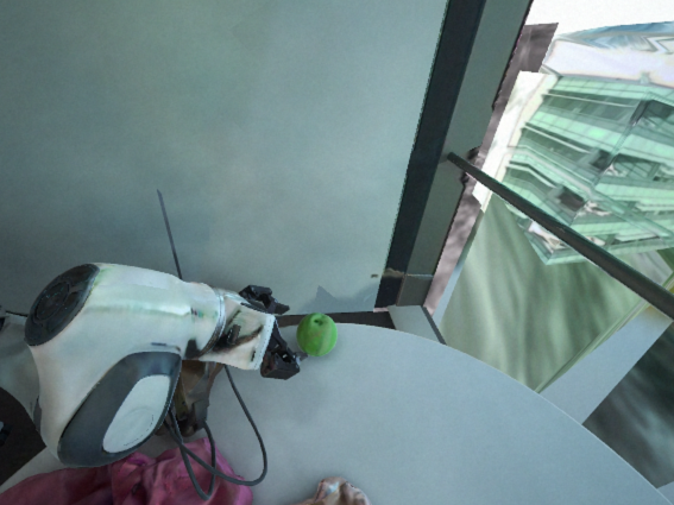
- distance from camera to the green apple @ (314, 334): 54.7cm
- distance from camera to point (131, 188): 112.1cm
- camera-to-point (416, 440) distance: 48.0cm
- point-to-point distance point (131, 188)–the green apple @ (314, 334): 101.1cm
